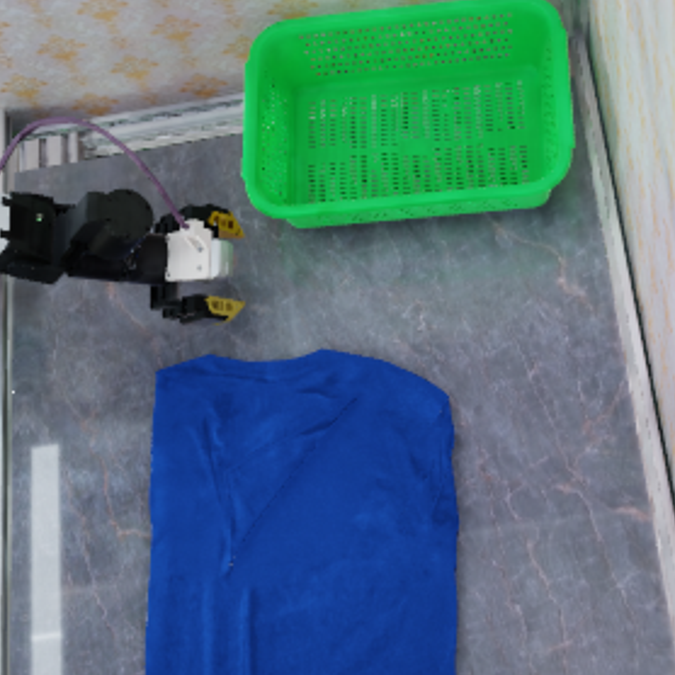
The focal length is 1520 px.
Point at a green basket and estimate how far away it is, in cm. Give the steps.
Pixel: (295, 190)
Endpoints: (242, 126), (570, 96)
Size in the image = √((570 - 242)² + (126 - 96)²) = 329 px
Actual size ≈ 37.3 cm
Distance = focal length · actual size / size in the image = 1520 · 37.3 / 329 = 172.3 cm
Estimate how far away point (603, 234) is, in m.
1.732
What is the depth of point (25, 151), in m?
1.923
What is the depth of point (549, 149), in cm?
173.0
